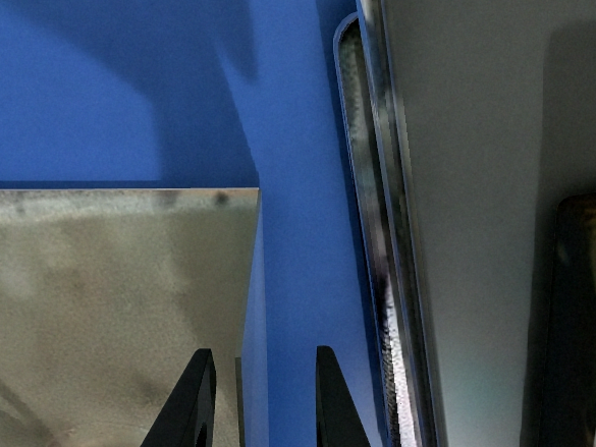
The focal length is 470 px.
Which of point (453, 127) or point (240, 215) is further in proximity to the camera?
point (240, 215)

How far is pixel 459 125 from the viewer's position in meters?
0.088

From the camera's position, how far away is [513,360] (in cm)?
11.2

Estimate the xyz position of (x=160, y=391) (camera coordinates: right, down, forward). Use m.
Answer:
(-0.052, 0.063, 0.178)

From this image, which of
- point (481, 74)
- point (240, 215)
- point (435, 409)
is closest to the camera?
point (481, 74)

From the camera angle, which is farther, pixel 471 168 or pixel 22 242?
pixel 22 242

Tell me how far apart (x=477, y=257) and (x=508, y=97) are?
0.033 meters

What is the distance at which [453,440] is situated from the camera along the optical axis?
0.407 feet

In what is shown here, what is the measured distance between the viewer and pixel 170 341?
0.168 metres

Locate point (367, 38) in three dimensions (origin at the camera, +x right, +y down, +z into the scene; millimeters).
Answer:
(13, -36, 91)

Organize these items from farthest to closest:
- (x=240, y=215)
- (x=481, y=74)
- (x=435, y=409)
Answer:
1. (x=240, y=215)
2. (x=435, y=409)
3. (x=481, y=74)

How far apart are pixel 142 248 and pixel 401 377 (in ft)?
0.303

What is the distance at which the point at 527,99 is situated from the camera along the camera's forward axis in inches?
3.38

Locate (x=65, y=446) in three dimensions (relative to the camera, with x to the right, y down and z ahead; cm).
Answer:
(-9.3, 9.0, 19.0)

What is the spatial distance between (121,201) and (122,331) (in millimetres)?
50

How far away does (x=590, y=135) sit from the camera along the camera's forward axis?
8.9 cm

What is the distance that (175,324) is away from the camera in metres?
0.165

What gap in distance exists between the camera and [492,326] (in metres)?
0.108

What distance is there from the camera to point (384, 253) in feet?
0.426

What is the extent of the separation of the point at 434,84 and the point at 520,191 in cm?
2.9

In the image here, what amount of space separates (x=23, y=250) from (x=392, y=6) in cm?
13.5

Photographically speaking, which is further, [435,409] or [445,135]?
[435,409]
